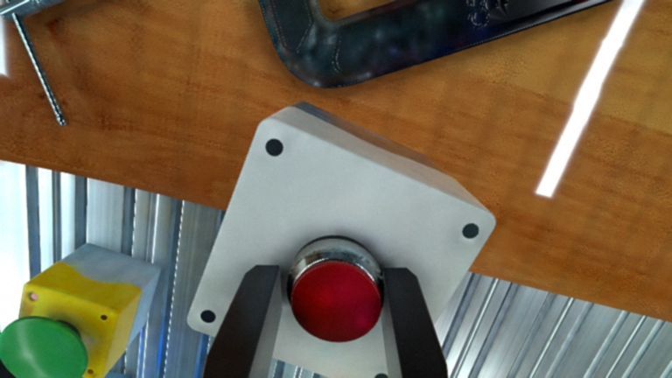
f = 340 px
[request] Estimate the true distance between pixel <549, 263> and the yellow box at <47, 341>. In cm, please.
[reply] roughly 40.4 cm
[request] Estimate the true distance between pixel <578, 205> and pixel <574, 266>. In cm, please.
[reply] roughly 6.1 cm
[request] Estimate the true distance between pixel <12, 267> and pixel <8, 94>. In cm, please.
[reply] roughly 15.9 cm
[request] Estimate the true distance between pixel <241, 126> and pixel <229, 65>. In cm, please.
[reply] roughly 4.7 cm
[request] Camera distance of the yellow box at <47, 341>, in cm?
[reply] roughly 23.1 cm
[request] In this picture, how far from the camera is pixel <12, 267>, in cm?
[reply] roughly 31.2 cm
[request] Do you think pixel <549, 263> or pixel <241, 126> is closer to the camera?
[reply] pixel <241, 126>
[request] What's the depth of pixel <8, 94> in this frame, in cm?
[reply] roughly 26.4 cm
